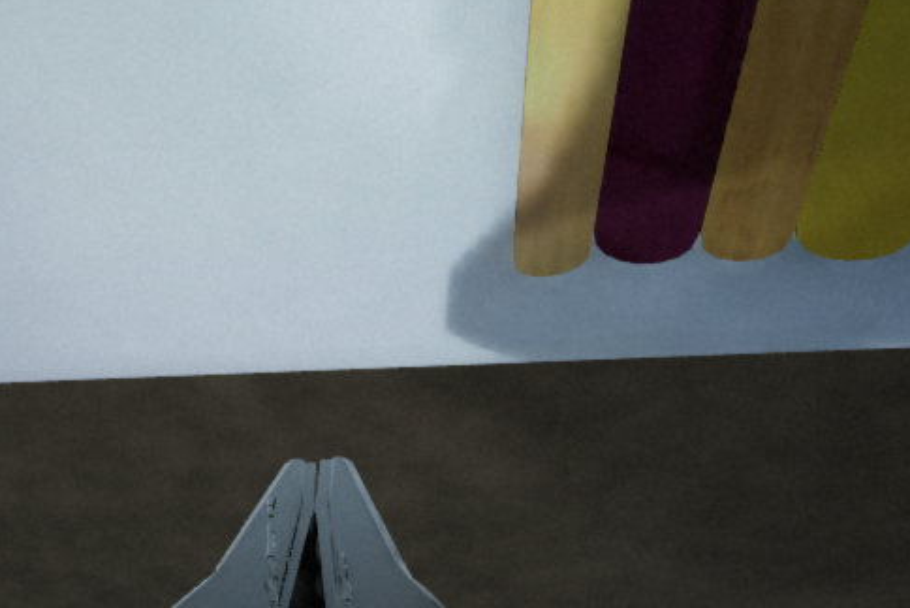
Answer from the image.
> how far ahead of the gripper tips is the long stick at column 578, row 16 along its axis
32 mm
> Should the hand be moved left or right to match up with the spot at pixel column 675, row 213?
right
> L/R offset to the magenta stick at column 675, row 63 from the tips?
37 mm right
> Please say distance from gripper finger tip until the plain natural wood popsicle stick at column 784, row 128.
62 mm
